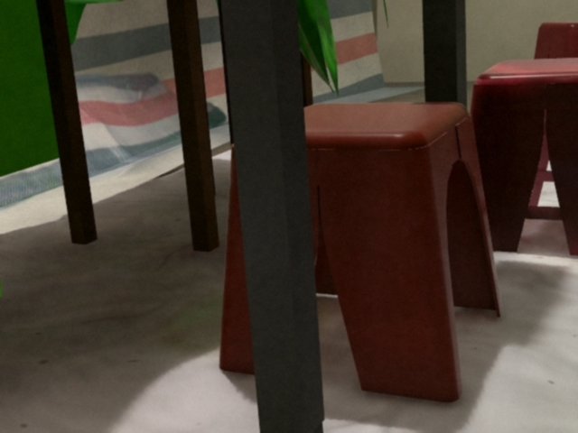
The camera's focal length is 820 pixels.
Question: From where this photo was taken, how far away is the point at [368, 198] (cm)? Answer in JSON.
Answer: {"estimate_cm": 75.5}

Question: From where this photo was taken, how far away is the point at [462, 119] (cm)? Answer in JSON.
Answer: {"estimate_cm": 86.8}

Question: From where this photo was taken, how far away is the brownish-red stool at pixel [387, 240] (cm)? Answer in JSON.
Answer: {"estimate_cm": 75.7}

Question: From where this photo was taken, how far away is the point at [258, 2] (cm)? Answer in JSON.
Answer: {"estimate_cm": 59.4}

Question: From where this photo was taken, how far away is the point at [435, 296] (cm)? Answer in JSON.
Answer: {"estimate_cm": 75.4}

